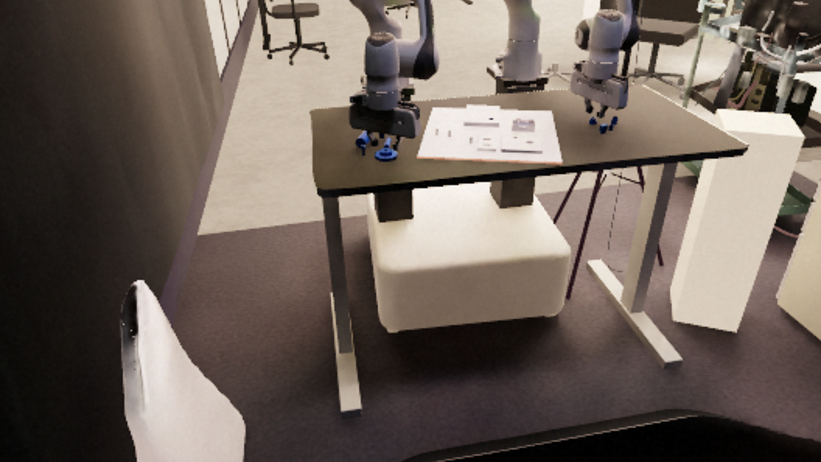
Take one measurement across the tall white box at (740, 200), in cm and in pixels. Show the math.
Actual span ≈ 80.9 cm
Endpoints: (707, 326), (764, 112)
Apparent span = √((764 − 707)² + (326 − 112)²) = 221 px
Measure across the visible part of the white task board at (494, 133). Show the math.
Actual span ≈ 38.3 cm
Endpoints: (424, 130), (556, 136)
Apparent span = √((556 − 424)² + (136 − 130)²) = 132 px
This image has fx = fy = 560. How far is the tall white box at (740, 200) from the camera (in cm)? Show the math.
Depth = focal length × actual span / apparent span = 560 × 80.9 / 221 = 205.0 cm
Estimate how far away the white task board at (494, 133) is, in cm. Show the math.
Depth = focal length × actual span / apparent span = 560 × 38.3 / 132 = 162.5 cm
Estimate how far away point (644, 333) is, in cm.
207.1
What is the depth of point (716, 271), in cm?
202.5
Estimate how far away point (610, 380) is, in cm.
193.0
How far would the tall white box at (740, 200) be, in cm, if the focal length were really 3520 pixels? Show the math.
Depth = focal length × actual span / apparent span = 3520 × 80.9 / 221 = 1288.5 cm
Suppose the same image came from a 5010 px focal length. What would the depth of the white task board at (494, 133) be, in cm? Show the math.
Depth = focal length × actual span / apparent span = 5010 × 38.3 / 132 = 1453.7 cm
